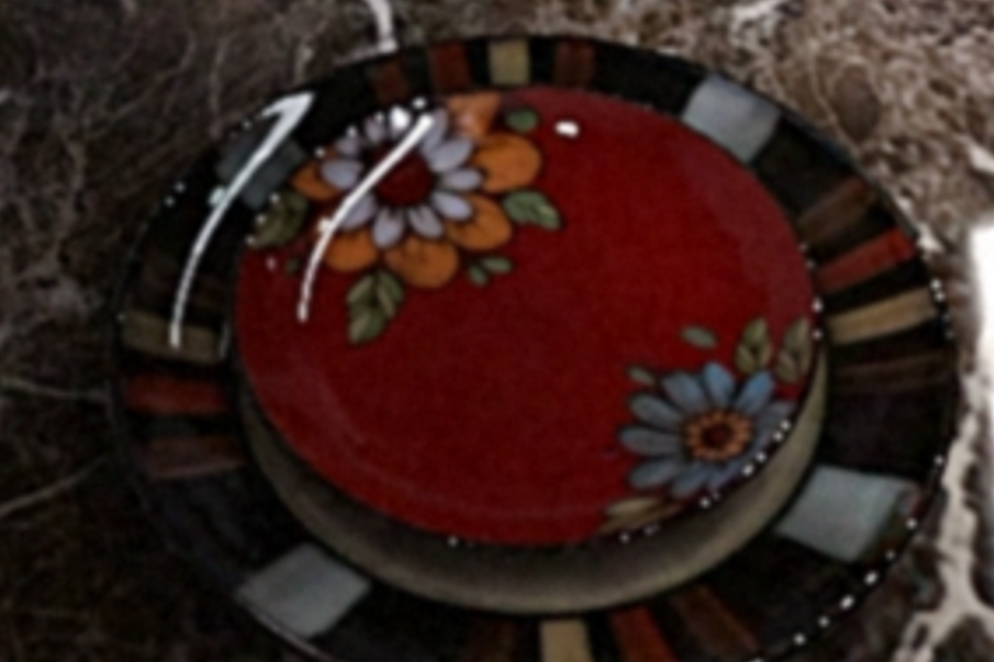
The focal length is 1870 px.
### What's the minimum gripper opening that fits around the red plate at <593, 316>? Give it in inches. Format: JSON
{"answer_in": 6.3}

